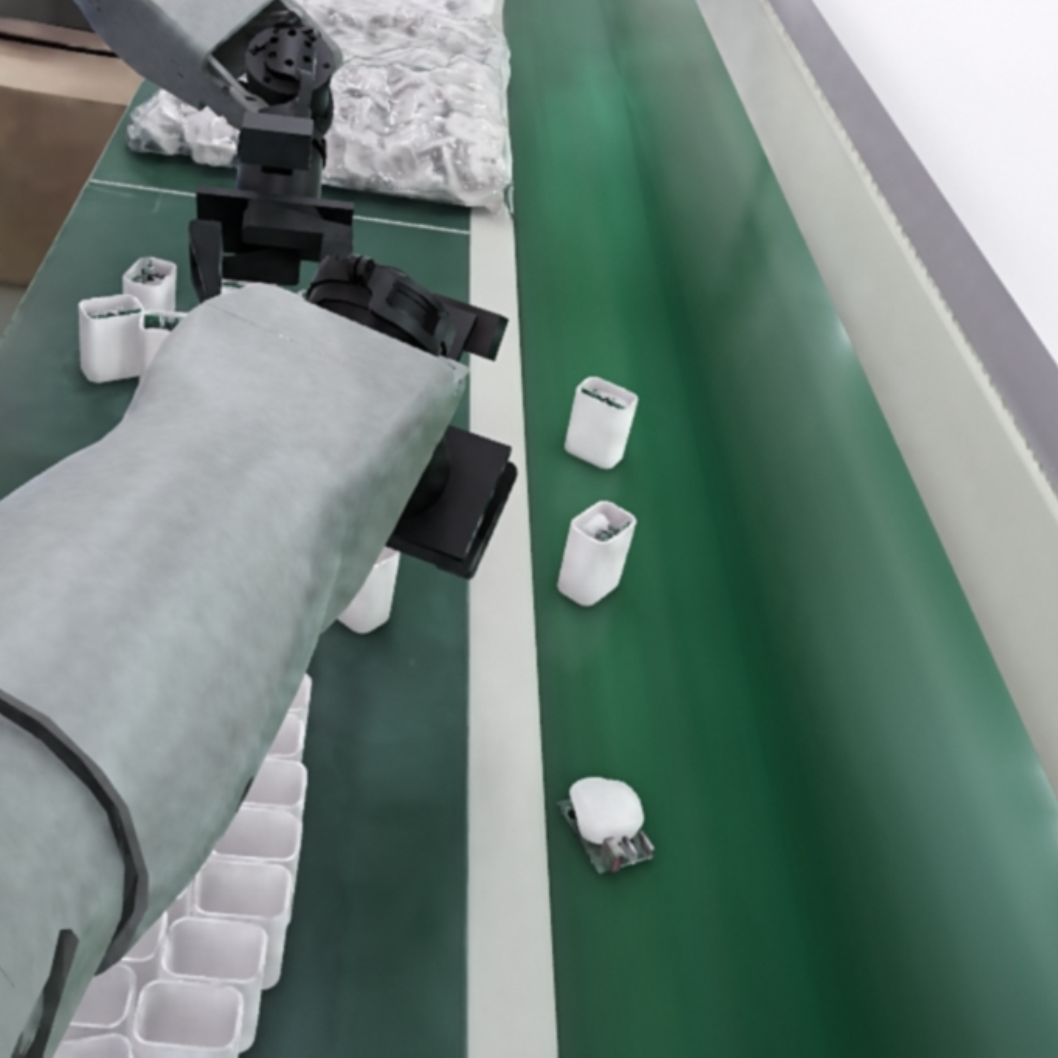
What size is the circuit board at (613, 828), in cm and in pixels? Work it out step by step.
Physical size ≈ 5.1 cm
Edge pixels: (583, 778), (634, 862)
Apparent size = sqrt((634 - 583)^2 + (862 - 778)^2) = 98 px
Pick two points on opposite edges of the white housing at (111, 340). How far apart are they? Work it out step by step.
Physical size ≈ 6.1 cm
Edge pixels: (111, 296), (111, 380)
Apparent size = 380 - 296 = 84 px
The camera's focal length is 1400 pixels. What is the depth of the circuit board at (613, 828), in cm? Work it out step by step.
Distance = focal length * physical size / apparent size = 1400 * 5.1 / 98 = 72.9 cm
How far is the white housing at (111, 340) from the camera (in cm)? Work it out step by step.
Distance = focal length * physical size / apparent size = 1400 * 6.1 / 84 = 101.7 cm
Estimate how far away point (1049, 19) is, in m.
0.52
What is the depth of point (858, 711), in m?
0.87
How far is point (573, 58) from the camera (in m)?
1.78
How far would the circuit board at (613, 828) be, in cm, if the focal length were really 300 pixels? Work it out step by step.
Distance = focal length * physical size / apparent size = 300 * 5.1 / 98 = 15.6 cm
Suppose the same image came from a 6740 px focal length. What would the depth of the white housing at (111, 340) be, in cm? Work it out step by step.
Distance = focal length * physical size / apparent size = 6740 * 6.1 / 84 = 489.5 cm
